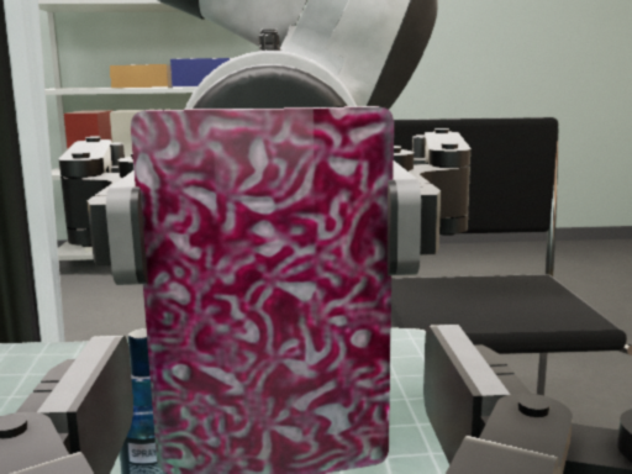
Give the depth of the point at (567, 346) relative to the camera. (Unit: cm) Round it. 134 cm
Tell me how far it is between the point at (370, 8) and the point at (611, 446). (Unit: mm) 283 mm
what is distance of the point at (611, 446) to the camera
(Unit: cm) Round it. 11 cm
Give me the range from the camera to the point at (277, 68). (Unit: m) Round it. 0.25 m
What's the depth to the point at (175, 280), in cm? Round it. 15 cm
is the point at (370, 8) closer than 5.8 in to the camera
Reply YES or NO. NO
